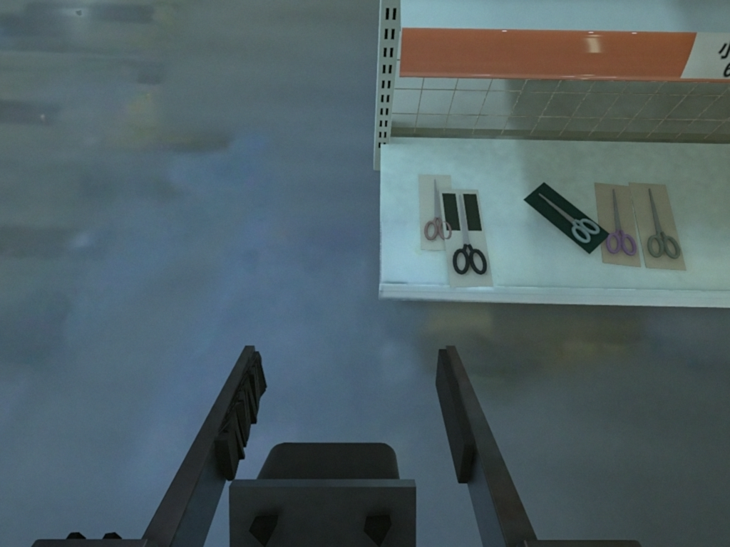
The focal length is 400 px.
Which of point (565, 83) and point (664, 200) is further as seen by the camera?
point (565, 83)

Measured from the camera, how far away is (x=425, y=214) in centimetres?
80.7

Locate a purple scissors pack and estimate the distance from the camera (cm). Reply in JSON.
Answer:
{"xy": [623, 235], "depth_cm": 78.5}

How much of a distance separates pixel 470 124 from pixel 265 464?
3.087 feet

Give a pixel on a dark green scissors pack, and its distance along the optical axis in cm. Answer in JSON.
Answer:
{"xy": [591, 232], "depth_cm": 78.3}

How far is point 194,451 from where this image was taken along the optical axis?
11.7 centimetres

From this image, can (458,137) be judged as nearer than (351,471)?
No

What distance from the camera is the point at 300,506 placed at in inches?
2.27

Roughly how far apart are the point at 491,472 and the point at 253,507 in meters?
0.076

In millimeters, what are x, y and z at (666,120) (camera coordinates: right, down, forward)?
(682, -345, 904)

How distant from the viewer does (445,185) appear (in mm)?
833

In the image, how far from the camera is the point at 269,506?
58 millimetres

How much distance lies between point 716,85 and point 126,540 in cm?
132.9

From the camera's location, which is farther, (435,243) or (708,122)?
(708,122)

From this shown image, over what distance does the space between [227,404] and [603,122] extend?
3.401ft

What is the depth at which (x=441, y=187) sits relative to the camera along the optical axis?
83.1 centimetres

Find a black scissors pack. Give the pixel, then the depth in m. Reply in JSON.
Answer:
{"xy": [473, 241], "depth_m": 0.782}

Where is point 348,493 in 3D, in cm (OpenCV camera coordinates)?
(-0.2, 3.2, 5.8)

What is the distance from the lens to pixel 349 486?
58 mm

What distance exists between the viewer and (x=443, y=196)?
2.672 feet
